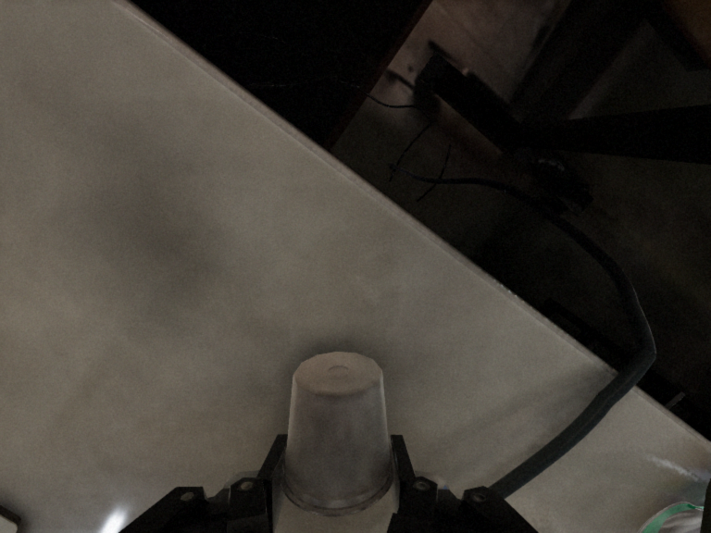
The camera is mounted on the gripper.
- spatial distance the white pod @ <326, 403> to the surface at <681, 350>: 187.9 cm
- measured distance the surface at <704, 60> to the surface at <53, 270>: 48.0 cm
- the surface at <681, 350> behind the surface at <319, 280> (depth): 124.3 cm
